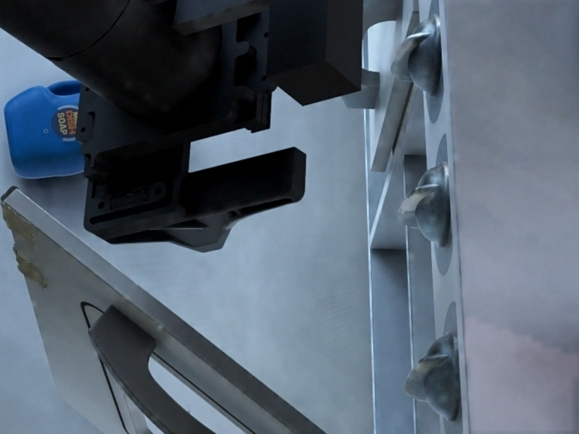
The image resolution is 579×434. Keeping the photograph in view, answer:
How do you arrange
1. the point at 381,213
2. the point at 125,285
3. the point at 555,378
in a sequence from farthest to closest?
the point at 381,213 > the point at 125,285 > the point at 555,378

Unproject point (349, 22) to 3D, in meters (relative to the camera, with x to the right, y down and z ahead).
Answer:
(0.022, -0.071, 0.539)

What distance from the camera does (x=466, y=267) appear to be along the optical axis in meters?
0.565

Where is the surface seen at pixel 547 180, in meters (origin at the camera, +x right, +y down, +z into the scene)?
(0.101, -0.014, 0.582)

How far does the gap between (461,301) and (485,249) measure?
0.078 ft

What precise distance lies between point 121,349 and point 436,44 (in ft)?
0.637

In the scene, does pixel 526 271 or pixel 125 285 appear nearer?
pixel 526 271

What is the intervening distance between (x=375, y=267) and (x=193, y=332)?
33.9cm

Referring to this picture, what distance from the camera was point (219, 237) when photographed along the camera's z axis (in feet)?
2.200

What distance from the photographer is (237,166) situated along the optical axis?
59.7 cm

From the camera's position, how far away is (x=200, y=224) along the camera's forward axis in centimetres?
65.3

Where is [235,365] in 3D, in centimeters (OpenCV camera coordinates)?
(-2.3, 6.4, 63.9)

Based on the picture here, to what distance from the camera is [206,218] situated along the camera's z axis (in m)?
0.650

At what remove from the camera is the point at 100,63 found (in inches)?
22.07

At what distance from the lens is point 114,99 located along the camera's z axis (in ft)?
1.929

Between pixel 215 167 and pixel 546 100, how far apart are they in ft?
0.448

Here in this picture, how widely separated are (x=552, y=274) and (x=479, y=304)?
3.1 cm

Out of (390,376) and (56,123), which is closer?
(390,376)

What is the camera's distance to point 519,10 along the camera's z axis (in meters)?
0.613

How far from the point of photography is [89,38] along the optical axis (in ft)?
1.797

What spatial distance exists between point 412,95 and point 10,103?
36.9cm

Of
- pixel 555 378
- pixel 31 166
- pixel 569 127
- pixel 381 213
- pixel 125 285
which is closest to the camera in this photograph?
pixel 555 378
